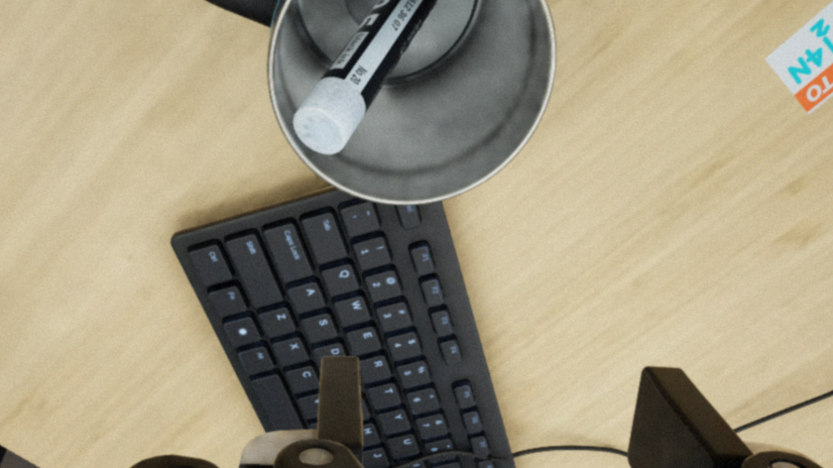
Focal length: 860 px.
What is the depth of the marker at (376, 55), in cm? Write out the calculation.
Actual size ~ 1.8 cm
Endpoints: (350, 38), (394, 67)
Size in the image = sqrt((394 - 350)**2 + (67 - 38)**2) = 53 px
Distance = focal length * actual size / size in the image = 860 * 1.8 / 53 = 29.2 cm
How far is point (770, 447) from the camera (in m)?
0.141
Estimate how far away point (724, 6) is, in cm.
36.8
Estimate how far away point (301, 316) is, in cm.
42.7
